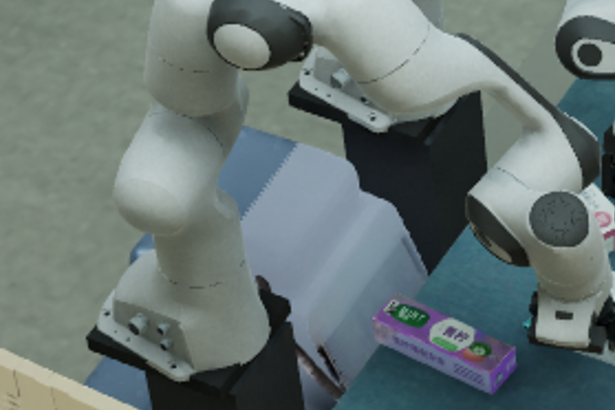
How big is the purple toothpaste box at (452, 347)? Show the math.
Physical size ≈ 19.0 cm
Edge pixels: (379, 313), (510, 374)
Size in the image = √((510 - 379)² + (374 - 313)²) = 145 px
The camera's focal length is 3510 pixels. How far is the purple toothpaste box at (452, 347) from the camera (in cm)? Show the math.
Depth = focal length × physical size / size in the image = 3510 × 19.0 / 145 = 459.9 cm
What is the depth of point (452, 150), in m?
4.818
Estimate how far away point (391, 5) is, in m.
3.962
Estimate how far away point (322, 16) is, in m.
3.957
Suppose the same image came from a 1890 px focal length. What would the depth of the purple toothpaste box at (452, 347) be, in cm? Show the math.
Depth = focal length × physical size / size in the image = 1890 × 19.0 / 145 = 247.7 cm
